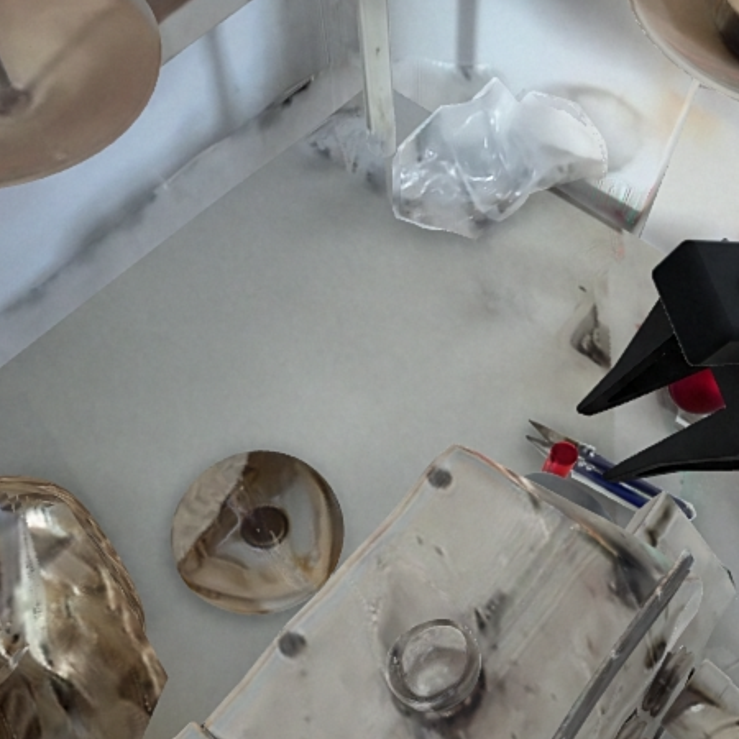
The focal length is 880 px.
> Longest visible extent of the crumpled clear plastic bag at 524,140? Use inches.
5.6 inches
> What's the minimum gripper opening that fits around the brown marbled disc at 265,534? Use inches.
3.6 inches
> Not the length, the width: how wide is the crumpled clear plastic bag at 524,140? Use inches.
3.0 inches
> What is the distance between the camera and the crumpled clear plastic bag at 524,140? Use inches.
23.4 inches
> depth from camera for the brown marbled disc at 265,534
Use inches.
18.9 inches
